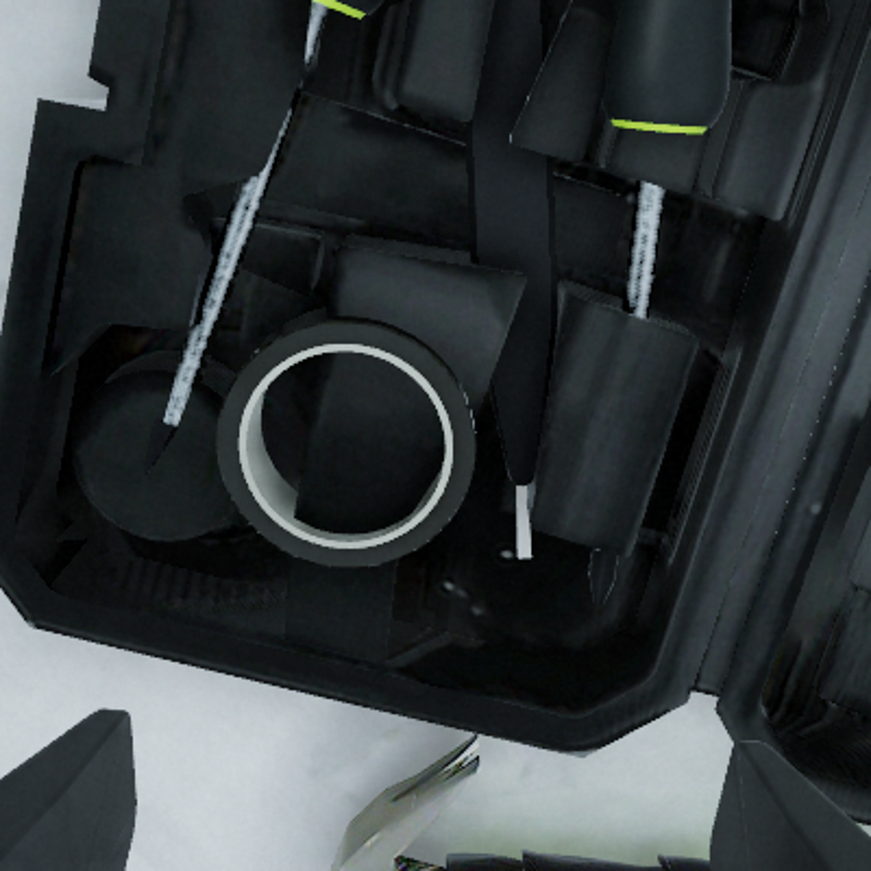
What is the depth value of the black tape roll? Answer in a sentence.
=> The camera is separated from the black tape roll by 23 centimeters.
Find the true width of the black tape roll. Answer in a sentence.
=> Width-wise, the black tape roll comes in at 5 centimeters.
